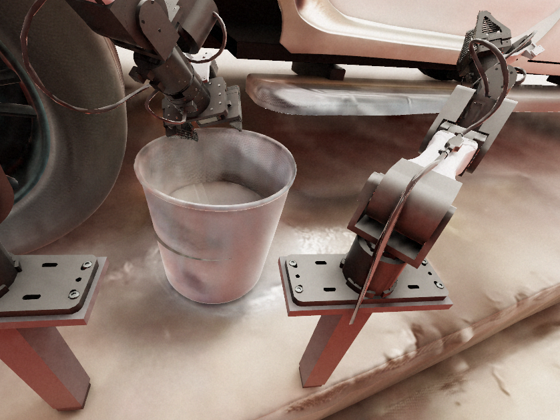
Is distance camera to the spot at [115, 158] smaller than 10 inches?
=> no
The grey bucket @ [244, 187] is how far from the spot at [109, 356], in inches?
=> approx. 18 inches
i need the depth for the spot at [529, 255]
I need it in inches.
=> approx. 39 inches
In this picture, how far from the camera is the grey bucket @ [244, 187], in inches?
=> approx. 29 inches
how far the spot at [386, 332] from the spot at [529, 255]
I need it in inches.
=> approx. 26 inches
